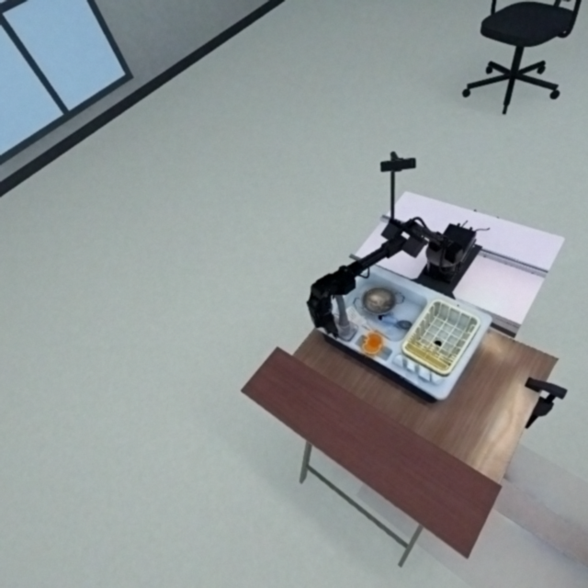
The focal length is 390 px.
I'm wondering how far the orange pumpkin at pixel <377, 342> is from the metal colander at pixel <378, 299>. In cm, please. Digits only.
Answer: 19.9
From the camera, how far is the metal colander at pixel <378, 299>? In cm, please. Digits only.
Answer: 115.9
So how far away from us is point <336, 344> in this picture? In cm, please. Digits only.
Answer: 108.8
